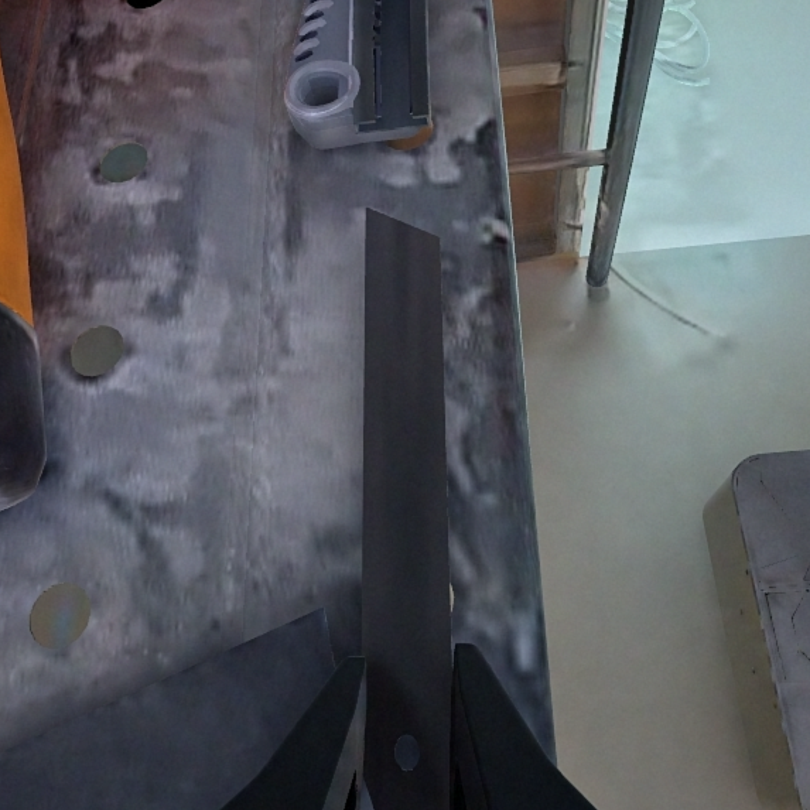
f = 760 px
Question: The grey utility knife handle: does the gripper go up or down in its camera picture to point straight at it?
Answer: up

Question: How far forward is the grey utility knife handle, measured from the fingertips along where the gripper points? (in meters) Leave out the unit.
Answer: 0.107

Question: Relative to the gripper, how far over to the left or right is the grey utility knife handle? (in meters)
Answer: left by 0.017

